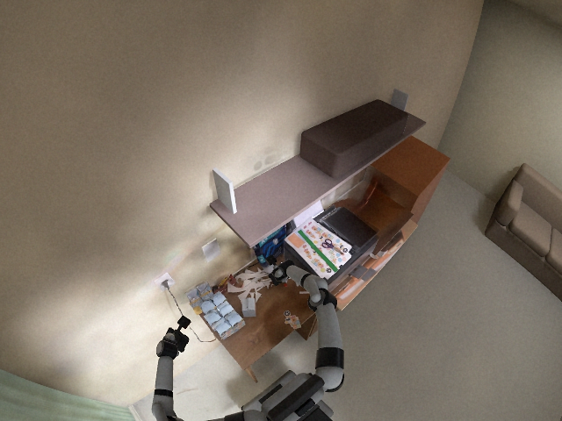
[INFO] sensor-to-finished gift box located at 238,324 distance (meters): 1.23
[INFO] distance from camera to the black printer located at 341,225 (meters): 1.53
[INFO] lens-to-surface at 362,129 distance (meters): 1.20
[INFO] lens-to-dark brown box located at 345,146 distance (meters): 1.10
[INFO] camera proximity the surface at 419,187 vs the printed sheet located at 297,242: printed sheet located at 297,242
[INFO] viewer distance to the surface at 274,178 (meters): 1.14
